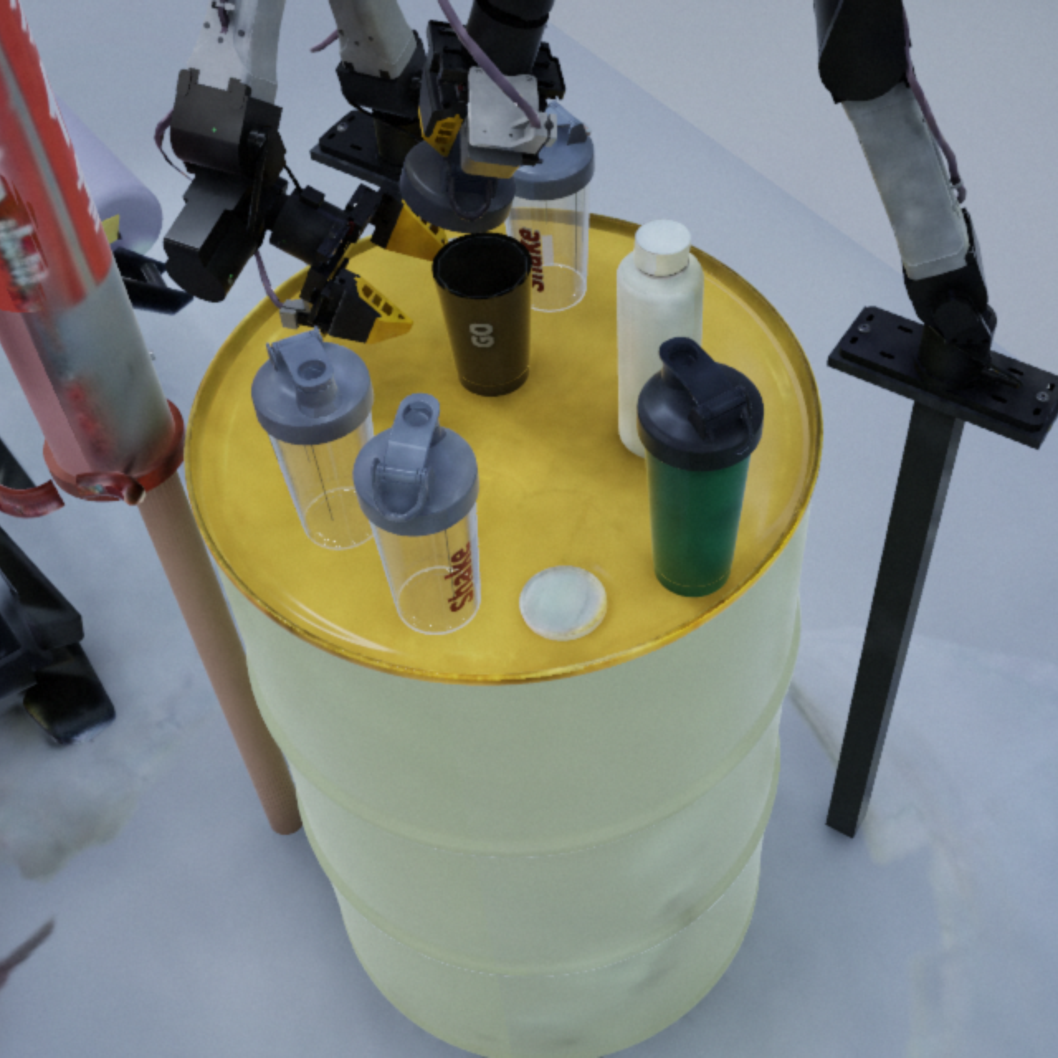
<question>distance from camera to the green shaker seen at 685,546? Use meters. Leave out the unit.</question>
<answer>1.18</answer>
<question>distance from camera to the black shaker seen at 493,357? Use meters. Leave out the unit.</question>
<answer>1.34</answer>
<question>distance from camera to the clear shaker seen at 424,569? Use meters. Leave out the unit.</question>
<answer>1.14</answer>
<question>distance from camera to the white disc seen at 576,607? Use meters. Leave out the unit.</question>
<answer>1.23</answer>
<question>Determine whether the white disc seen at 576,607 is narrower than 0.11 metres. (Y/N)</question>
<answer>Y.</answer>
